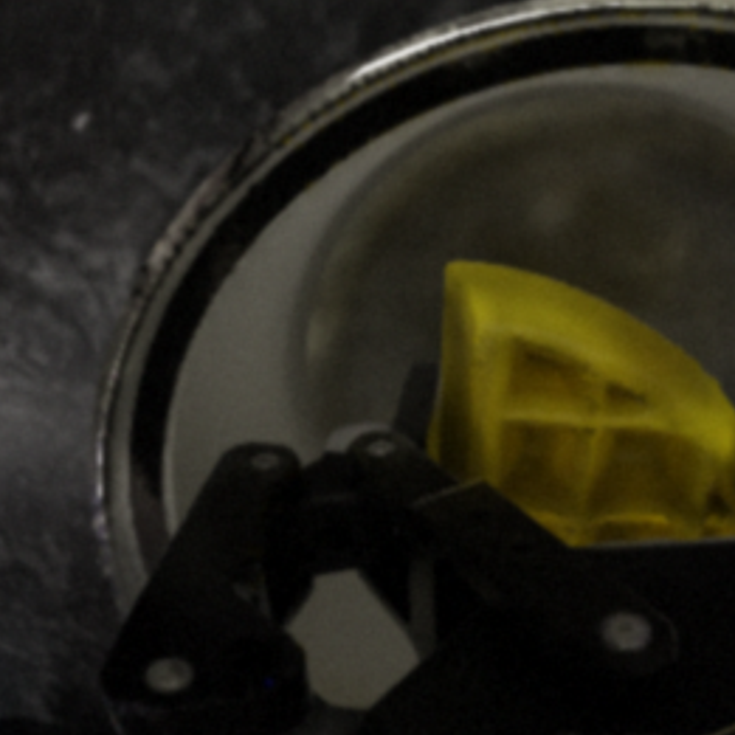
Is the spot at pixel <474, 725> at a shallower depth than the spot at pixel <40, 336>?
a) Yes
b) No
a)
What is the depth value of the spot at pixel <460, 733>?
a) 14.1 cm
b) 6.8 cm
b)
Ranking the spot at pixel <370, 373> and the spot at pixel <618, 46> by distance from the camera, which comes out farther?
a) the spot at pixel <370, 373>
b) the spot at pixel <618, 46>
a)
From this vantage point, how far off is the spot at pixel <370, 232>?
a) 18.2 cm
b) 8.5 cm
a)
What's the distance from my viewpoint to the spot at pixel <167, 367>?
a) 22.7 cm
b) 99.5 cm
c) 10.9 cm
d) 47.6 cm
c)
